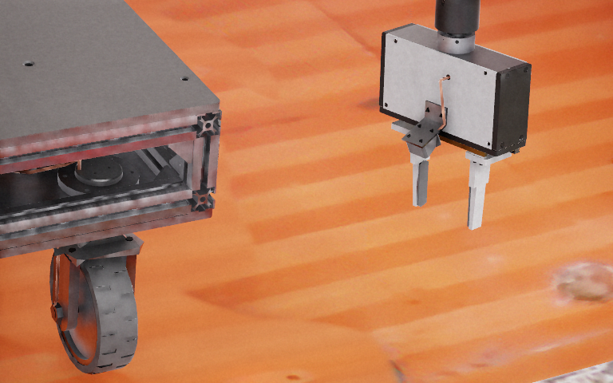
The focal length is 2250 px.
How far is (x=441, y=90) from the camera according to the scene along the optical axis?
83.09 inches

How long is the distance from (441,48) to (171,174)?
401 millimetres

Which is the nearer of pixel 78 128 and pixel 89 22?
pixel 78 128

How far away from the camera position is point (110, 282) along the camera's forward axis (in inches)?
95.74

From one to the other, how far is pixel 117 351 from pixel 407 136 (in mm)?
492

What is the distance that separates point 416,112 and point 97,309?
0.47m

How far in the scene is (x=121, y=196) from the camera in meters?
2.34

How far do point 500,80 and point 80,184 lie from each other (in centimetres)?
53.7

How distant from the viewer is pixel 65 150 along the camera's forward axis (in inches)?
89.37

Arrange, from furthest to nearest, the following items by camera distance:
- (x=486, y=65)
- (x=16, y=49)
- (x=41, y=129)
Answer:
(x=16, y=49) → (x=41, y=129) → (x=486, y=65)

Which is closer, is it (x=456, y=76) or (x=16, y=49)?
(x=456, y=76)

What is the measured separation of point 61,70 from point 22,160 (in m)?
0.15

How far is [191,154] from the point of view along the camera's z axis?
2340 millimetres

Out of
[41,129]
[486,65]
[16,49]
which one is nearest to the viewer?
[486,65]

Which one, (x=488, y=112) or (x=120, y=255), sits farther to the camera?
(x=120, y=255)

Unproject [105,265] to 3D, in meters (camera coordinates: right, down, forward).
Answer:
(-0.218, 0.080, 2.441)

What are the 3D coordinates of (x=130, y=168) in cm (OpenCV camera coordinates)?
(-19.0, -2.5, 242.9)

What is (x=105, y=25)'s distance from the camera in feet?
8.05

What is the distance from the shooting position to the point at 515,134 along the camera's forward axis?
210.7 centimetres

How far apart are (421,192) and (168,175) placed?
313 millimetres

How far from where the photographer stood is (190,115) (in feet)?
7.59

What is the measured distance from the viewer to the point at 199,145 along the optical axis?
2.34 m

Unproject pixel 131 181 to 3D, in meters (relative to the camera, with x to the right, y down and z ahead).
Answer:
(-0.187, -0.011, 2.406)
